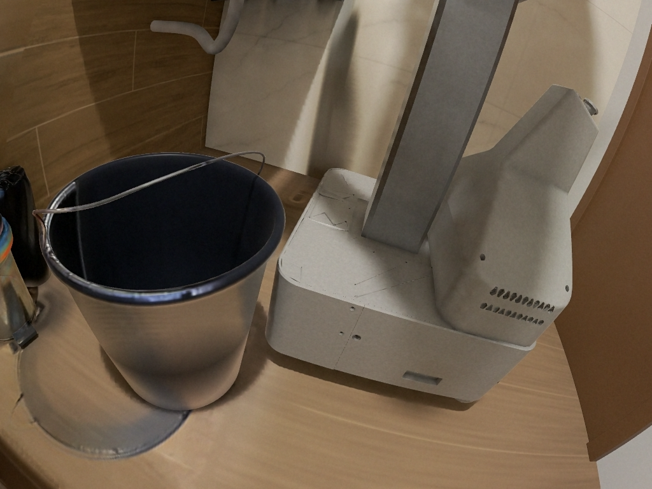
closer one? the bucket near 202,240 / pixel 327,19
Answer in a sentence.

The bucket near 202,240 is the nearer one.

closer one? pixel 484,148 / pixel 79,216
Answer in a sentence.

Pixel 79,216 is the nearer one.

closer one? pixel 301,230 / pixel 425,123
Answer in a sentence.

Pixel 425,123 is the nearer one.

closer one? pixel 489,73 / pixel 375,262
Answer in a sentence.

Pixel 489,73 is the nearer one.

